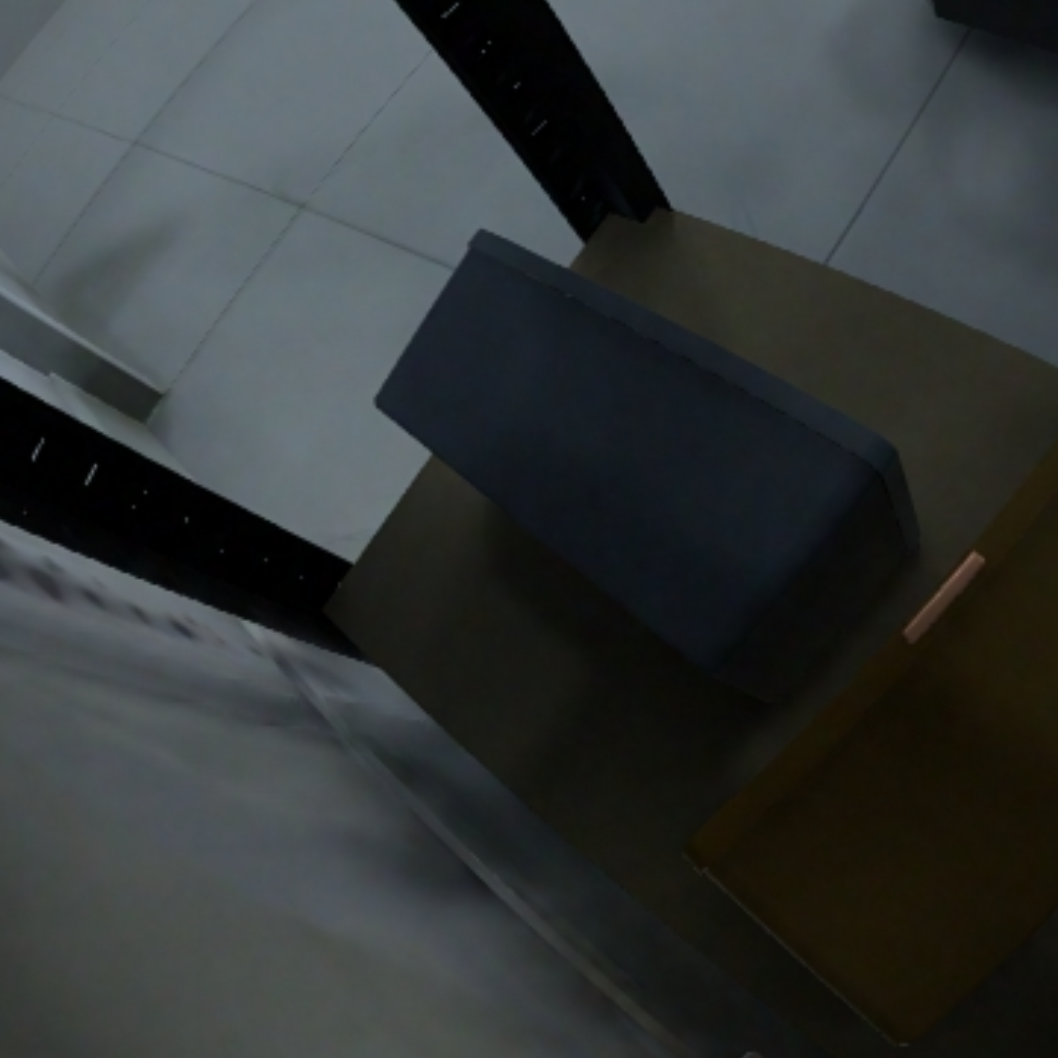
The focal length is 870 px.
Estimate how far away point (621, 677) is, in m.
0.386
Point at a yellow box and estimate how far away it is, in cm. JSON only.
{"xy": [1000, 803], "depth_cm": 20.4}
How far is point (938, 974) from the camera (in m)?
0.195
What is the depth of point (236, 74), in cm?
121.6
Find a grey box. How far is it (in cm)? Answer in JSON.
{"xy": [621, 445], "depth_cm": 30.9}
